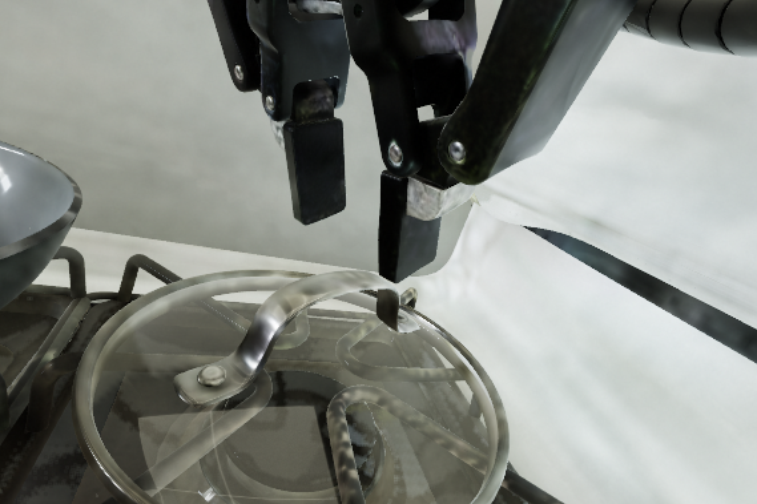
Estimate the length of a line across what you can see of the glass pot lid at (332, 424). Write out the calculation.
Actual size ≈ 15.1 cm
Edge pixels: (73, 424), (508, 424)
Size in pixels = 508 − 73 = 435 px
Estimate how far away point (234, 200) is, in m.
0.350
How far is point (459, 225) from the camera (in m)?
0.440
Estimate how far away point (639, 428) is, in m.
0.220
